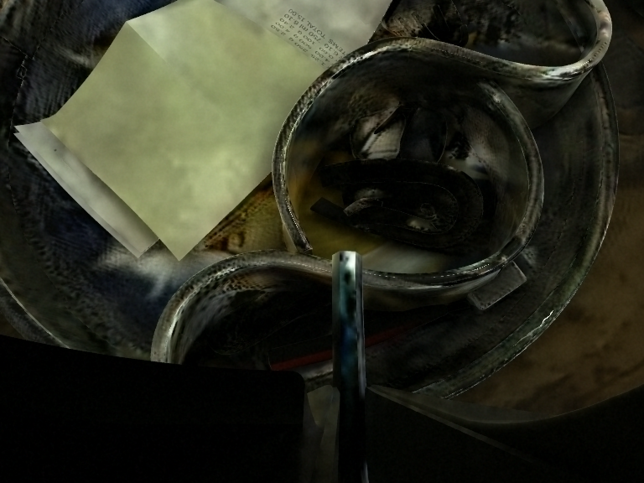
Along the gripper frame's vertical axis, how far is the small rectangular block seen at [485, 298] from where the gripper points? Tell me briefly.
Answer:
Move the gripper 2.2 cm down.
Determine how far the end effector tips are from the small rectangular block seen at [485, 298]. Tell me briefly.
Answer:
9.4 cm.
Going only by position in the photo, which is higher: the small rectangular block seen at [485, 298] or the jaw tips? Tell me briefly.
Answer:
The small rectangular block seen at [485, 298] is higher in the photo.
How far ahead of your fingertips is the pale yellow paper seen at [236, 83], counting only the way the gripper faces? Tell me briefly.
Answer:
15.5 cm.
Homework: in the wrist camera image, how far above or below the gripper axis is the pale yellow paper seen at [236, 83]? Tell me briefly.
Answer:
Looks like 4.3 cm up.
